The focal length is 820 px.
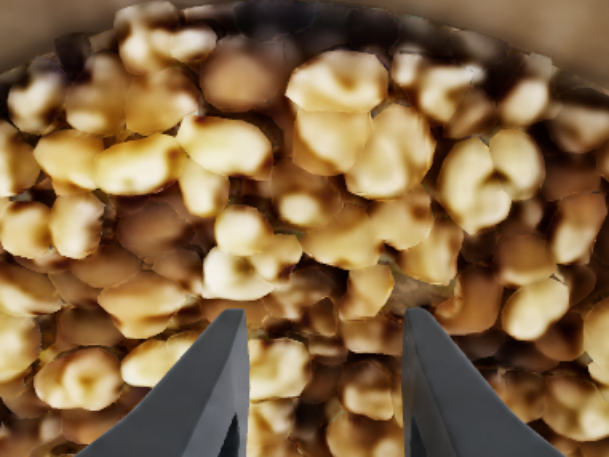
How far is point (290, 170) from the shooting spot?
159mm

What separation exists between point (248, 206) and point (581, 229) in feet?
0.223

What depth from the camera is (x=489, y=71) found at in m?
0.168

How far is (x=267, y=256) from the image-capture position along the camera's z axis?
0.167m

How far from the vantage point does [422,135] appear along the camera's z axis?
15.6 cm

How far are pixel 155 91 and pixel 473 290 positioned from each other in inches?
3.05

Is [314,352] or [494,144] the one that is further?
[314,352]

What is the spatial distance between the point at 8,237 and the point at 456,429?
10.8cm

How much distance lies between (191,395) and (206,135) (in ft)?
0.241

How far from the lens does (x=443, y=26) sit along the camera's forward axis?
6.51 inches

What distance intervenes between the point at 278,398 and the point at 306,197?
0.069 meters

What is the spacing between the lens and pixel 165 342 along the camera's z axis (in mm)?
191

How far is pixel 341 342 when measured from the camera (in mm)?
199

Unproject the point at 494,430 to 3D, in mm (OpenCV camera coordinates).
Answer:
(18, 19, 79)

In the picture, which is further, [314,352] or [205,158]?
[314,352]

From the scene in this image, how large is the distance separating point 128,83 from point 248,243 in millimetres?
39

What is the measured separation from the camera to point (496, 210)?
0.529ft

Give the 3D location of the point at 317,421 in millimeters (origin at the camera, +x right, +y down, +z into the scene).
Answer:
(3, 50, 215)

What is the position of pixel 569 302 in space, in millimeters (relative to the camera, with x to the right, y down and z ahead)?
(59, 16, 181)

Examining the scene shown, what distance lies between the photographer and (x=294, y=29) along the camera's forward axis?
0.157m
